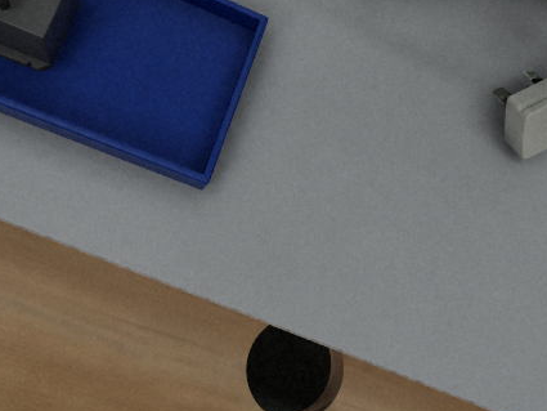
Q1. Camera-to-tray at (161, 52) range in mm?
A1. Maybe 259 mm.

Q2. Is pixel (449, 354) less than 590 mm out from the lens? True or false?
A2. True

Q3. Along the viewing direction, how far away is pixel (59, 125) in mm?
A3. The camera is 230 mm from pixel (59, 125).

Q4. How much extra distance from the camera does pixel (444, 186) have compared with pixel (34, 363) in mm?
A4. About 45 mm.

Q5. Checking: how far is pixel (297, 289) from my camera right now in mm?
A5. Estimated at 264 mm.

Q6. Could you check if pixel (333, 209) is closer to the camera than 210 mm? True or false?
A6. False

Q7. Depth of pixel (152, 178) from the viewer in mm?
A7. 253 mm or so.

